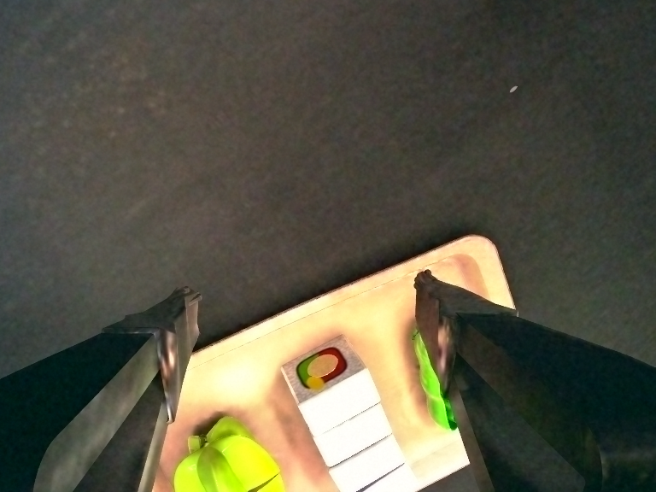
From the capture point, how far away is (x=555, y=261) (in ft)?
1.118

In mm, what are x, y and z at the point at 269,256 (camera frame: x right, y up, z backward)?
(-28, -5, -282)

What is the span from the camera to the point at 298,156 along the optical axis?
269 millimetres

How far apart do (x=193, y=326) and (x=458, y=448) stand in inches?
10.39

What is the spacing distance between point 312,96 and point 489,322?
171 mm

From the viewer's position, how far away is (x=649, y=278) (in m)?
0.370

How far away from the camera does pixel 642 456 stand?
74 mm

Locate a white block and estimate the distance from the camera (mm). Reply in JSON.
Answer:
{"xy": [334, 448], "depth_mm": 286}

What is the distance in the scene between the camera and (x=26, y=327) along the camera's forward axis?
258mm

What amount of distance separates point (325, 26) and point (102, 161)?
0.111 metres

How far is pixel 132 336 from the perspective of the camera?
0.114 metres

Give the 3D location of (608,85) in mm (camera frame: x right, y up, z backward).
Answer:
(148, 85, -309)

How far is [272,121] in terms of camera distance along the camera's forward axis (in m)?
0.260

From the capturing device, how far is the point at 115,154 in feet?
0.800

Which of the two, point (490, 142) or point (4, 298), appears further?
point (490, 142)

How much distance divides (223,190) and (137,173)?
37 millimetres

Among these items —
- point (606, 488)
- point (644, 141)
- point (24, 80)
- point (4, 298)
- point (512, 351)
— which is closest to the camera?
point (606, 488)

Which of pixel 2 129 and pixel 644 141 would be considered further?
pixel 644 141
